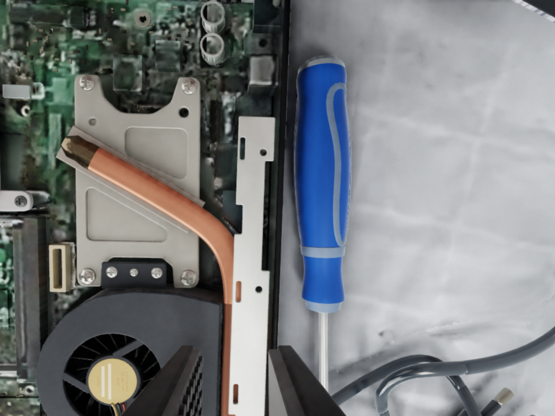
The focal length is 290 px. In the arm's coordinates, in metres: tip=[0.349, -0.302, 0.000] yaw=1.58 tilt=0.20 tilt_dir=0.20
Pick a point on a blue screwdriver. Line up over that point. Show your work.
Blue screwdriver: at (332, 206)
Where the gripper would land: (234, 349)
Offset right in the image ≈ 0.035 m
Offset up in the image ≈ 0.053 m
Image right, in the arm's axes = (cos(yaw), sin(yaw)) = (cos(1.58), sin(1.58)) = (-0.009, 1.000)
Image up, in the arm's axes = (-sin(yaw), cos(yaw)) = (-1.000, -0.009)
Move = offset right × image right + offset up × image up = 0.035 × (-0.009, 1.000) + 0.053 × (-1.000, -0.009) = (-0.053, 0.035) m
Target = tip + move = (0.349, -0.302) + (-0.053, 0.035) = (0.296, -0.267) m
Distance to move = √((-0.053)² + 0.035²) = 0.064 m
Lined up already (within 0.02 m)? 0.064 ≥ 0.02, so no
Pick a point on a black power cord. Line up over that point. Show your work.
Black power cord: at (398, 368)
Where the gripper would land: (234, 349)
Offset right in the image ≈ 0.072 m
Offset up in the image ≈ -0.019 m
Image right, in the arm's axes = (cos(yaw), sin(yaw)) = (cos(1.58), sin(1.58)) = (-0.009, 1.000)
Image up, in the arm's axes = (-sin(yaw), cos(yaw)) = (-1.000, -0.009)
Move = offset right × image right + offset up × image up = 0.072 × (-0.009, 1.000) + (-0.019) × (-1.000, -0.009) = (0.018, 0.072) m
Target = tip + move = (0.349, -0.302) + (0.018, 0.072) = (0.367, -0.230) m
Distance to move = √(0.018² + 0.072²) = 0.074 m
Lined up already (within 0.02 m)? 0.074 ≥ 0.02, so no
